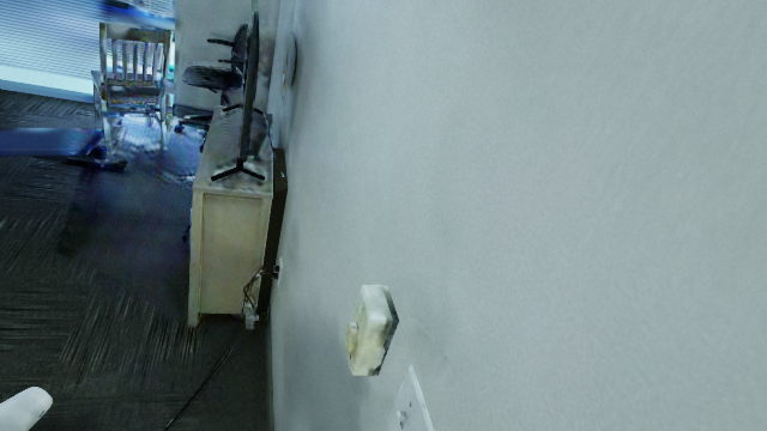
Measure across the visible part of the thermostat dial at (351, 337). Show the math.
Actual span ≈ 4.2 cm
Endpoints: (351, 322), (351, 353)
Apparent span = 353 − 322 = 31 px
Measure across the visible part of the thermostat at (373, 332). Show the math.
Actual span ≈ 13.0 cm
Endpoints: (369, 375), (378, 285)
Apparent span = √((378 − 369)² + (375 − 285)²) = 90 px
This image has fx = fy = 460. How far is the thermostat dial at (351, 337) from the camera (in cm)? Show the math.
Depth = focal length × actual span ÷ apparent span = 460 × 4.2 ÷ 31 = 62.3 cm
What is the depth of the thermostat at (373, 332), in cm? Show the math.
Depth = focal length × actual span ÷ apparent span = 460 × 13.0 ÷ 90 = 66.4 cm
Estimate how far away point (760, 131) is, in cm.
21.3
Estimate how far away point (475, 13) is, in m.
0.494
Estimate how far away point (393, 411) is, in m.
0.587
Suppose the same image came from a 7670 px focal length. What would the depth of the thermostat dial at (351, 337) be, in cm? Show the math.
Depth = focal length × actual span ÷ apparent span = 7670 × 4.2 ÷ 31 = 1039.2 cm
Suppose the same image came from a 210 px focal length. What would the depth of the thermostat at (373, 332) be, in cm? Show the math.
Depth = focal length × actual span ÷ apparent span = 210 × 13.0 ÷ 90 = 30.3 cm
